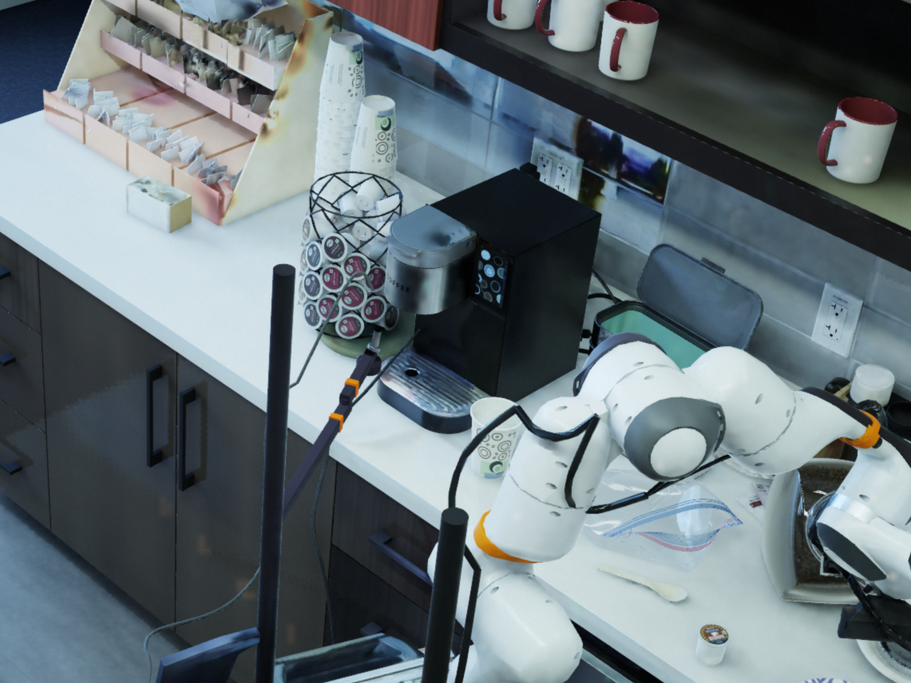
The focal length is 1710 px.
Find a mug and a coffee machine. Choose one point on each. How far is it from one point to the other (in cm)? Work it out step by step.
Mug: pixel (862, 151), depth ≈ 233.4 cm
Coffee machine: pixel (505, 247), depth ≈ 278.1 cm
Difference in the image plane ≈ 47.7 cm
Depth difference = 278.1 - 233.4 = 44.7 cm
Distance = √(difference in the image plane² + depth difference²) = √(47.7² + 44.7²) = 65.4 cm
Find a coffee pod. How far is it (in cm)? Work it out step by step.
Position in the image: (712, 640)
Edge pixels: (712, 665), (714, 622)
Size in pixels = √((714 - 712)² + (665 - 622)²) = 43 px
Actual size ≈ 6.2 cm
Depth = focal length × actual size / size in pixels = 1710 × 6.2 / 43 = 246.6 cm
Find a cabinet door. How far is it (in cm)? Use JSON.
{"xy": [133, 419], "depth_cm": 330.1}
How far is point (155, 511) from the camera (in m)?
3.375
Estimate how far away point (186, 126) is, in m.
3.588
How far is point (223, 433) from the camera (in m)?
3.099
